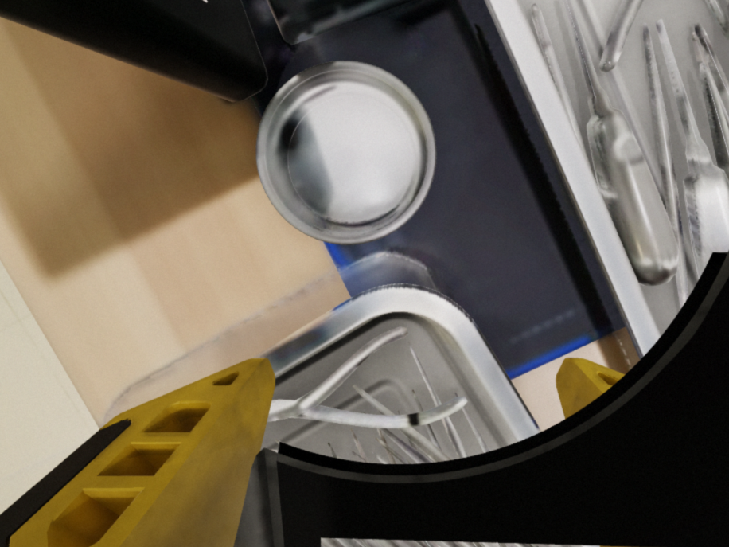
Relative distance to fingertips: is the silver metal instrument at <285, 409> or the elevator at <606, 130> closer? The silver metal instrument
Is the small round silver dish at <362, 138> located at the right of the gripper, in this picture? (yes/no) No
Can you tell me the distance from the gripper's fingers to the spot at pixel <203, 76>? 4 inches
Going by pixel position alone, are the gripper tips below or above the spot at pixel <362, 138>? Below
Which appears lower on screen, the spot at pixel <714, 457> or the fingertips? The spot at pixel <714, 457>
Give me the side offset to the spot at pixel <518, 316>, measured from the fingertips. Right 2 inches
